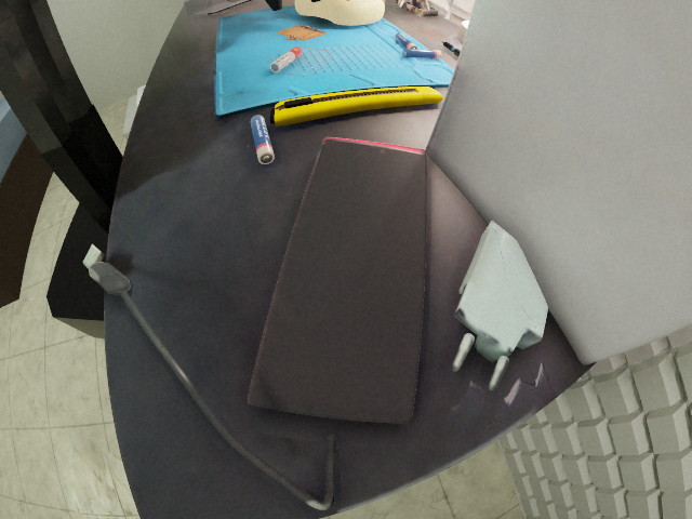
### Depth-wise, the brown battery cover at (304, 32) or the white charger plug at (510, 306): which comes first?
white charger plug

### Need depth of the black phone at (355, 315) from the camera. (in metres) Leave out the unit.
0.12

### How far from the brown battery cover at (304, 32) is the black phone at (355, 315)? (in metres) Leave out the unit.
0.33

